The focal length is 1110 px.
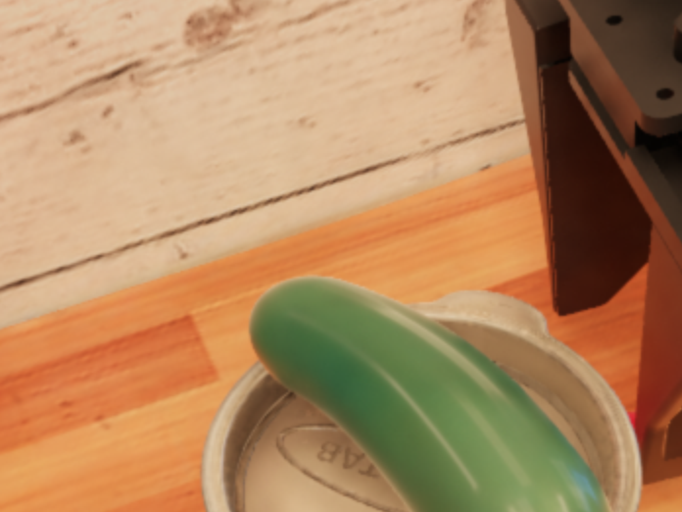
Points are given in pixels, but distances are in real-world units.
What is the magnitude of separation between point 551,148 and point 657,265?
60 millimetres

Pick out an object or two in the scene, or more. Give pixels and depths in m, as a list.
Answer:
- green cucumber (416, 424): 0.144 m

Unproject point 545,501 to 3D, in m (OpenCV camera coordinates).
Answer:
(0.024, 0.029, 0.132)

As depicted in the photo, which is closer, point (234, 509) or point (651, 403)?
point (234, 509)

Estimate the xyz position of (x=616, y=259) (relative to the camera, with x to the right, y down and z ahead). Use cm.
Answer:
(6.1, 0.1, 25.8)

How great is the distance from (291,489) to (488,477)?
0.152 feet

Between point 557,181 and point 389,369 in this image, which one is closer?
point 389,369

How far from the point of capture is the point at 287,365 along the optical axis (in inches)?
6.52

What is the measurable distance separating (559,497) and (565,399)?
0.049 m

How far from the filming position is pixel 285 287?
0.171 meters

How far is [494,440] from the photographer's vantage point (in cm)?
13.8

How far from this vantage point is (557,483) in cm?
13.4

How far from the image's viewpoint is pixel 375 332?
0.512 ft

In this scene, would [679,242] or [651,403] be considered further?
[651,403]

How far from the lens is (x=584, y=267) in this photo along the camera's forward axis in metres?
0.258

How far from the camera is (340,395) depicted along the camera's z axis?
0.156 m

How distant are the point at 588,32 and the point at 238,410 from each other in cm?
8.1

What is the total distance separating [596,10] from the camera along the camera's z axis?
187 mm
